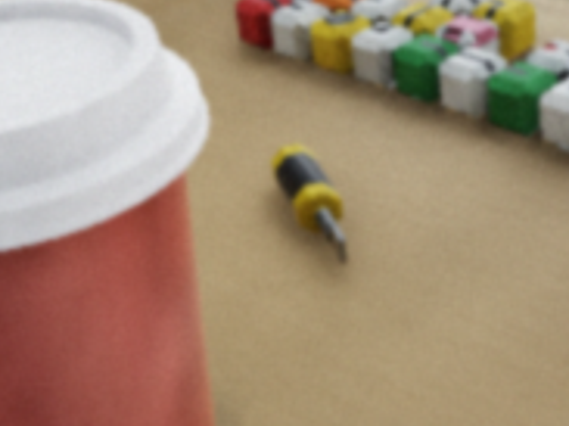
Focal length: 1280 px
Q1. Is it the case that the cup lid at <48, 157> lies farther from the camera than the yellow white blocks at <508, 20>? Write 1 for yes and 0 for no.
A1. 0

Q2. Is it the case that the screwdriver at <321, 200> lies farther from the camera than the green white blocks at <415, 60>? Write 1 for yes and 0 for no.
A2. 0

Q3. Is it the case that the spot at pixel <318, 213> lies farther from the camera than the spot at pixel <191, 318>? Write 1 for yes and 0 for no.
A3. 1

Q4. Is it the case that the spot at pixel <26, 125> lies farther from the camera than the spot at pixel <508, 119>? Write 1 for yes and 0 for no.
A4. 0

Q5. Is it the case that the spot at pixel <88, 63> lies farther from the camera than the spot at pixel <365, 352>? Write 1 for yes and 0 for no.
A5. 0

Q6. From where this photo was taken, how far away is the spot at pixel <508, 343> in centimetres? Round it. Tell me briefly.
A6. Somewhere near 49 cm.

